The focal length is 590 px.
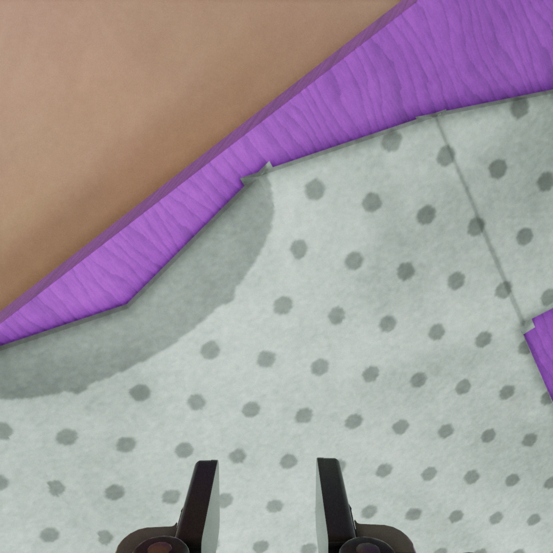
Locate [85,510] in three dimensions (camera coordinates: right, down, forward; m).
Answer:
(-0.085, 0.104, 0.264)

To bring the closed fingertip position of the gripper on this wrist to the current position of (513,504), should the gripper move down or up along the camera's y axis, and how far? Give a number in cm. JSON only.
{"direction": "down", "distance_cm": 6.5}

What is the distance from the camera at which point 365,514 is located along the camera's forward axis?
0.992ft

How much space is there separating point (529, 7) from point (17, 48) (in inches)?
8.59

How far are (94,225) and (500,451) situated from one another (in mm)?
239

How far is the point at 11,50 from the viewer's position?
26.6 cm

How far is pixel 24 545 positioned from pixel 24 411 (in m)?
0.07

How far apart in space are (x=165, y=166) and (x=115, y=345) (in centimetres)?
10.2

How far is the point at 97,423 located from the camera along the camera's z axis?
25.0 cm

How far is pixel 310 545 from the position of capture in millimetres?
302

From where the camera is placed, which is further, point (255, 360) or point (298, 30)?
point (298, 30)

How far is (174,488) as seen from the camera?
0.888 feet

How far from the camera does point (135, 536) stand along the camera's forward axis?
134 mm

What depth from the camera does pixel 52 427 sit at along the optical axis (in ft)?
0.81

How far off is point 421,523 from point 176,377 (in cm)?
16.0

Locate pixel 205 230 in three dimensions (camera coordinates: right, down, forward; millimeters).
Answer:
(-28, -18, 231)

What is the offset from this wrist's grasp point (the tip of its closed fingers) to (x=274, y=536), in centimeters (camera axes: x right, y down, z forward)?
(0.2, 6.9, 12.9)

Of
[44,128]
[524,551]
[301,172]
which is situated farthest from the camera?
[524,551]

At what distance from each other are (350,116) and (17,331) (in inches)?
6.15

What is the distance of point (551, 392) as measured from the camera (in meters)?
0.31

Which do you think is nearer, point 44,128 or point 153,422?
point 153,422

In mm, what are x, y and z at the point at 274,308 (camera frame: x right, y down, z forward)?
(-1, 13, 250)

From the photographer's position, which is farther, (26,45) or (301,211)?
(26,45)

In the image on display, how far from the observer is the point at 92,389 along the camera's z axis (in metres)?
0.24

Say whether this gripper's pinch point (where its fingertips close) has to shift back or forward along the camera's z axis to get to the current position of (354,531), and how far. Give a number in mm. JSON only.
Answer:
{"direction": "back", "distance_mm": 34}

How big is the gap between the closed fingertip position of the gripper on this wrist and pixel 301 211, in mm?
113

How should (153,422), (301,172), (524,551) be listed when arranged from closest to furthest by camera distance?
1. (301,172)
2. (153,422)
3. (524,551)
